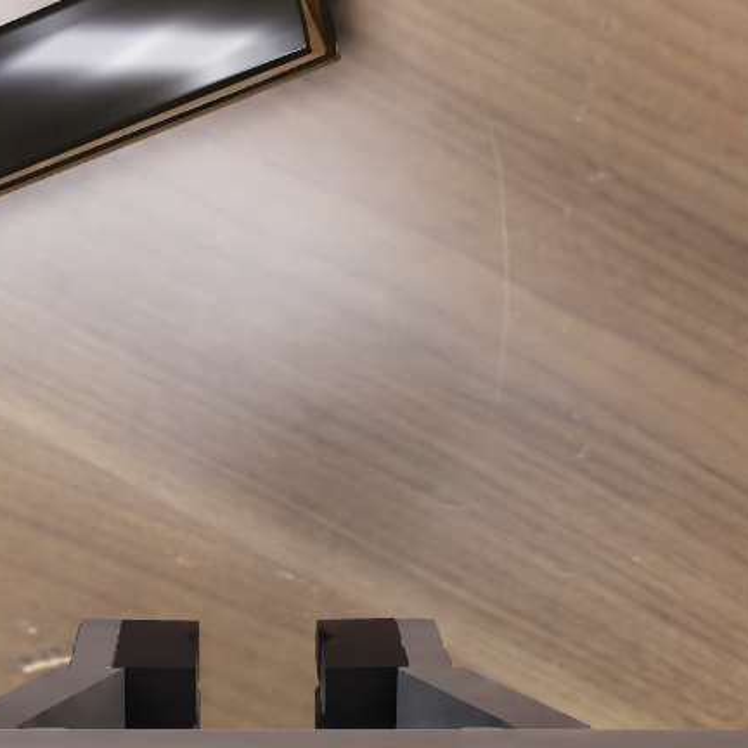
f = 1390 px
Q: If the gripper were to line up with the black stapler near (64, 118), would it shift left or right? Use a full sentence.
A: For alignment with the black stapler near (64, 118), the direction of travel is left.
Q: What's the along-axis gap between the gripper tips and the black stapler near (64, 118) (centimetres)? Use a full sentence.
A: The along-axis distance from the fingertips to the black stapler near (64, 118) works out to 14.1 centimetres.
Q: Quick check: fingertips to point (4, 388), along the approach axis, how far (centimetres)? Use a full sentence.
A: The gripper's remaining advance to be level with point (4, 388) is 19.7 centimetres.
Q: How much lateral travel brings the tool tip in line with point (710, 227) (centimetres)? Use a full sentence.
A: The arm's lateral step to align the jaws with point (710, 227) is 12.1 centimetres to the right.
Q: Could you work out how far sideways the hand must move to line up with point (4, 388) (centimetres)? Use a full sentence.
A: Relative to the jaws, the side-to-side position of point (4, 388) is 6.4 centimetres to the left.
Q: wrist cam says up or down from the gripper axis for the black stapler near (64, 118)? Use a full sentence.
A: For the jaws to point directly at the black stapler near (64, 118), the camera frame direction is up.
